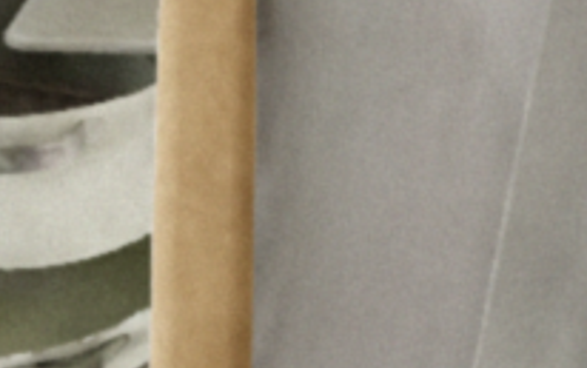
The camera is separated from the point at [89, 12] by 0.614 m.
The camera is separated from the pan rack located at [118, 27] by 0.589 m.
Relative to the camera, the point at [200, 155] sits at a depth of 0.069 m.
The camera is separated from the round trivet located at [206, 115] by 0.069 m.
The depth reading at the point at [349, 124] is 0.112 m.
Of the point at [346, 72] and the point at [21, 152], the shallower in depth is the point at [346, 72].
